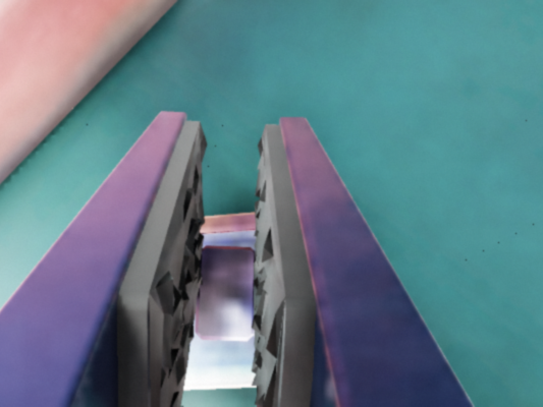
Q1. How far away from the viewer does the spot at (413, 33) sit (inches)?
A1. It's roughly 5.3 in from the lens.

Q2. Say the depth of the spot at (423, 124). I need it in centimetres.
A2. Estimated at 12.8 cm.

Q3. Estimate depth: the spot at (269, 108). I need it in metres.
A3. 0.127 m from the camera.

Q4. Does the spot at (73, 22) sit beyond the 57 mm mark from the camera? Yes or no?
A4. yes

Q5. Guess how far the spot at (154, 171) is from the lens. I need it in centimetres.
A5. About 6.3 cm from the camera.

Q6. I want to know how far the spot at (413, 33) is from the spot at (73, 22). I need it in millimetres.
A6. approx 68 mm

